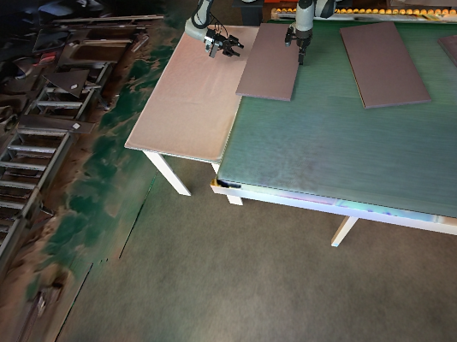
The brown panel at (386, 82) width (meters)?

0.32 m.

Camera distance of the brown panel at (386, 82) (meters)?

1.42 m.

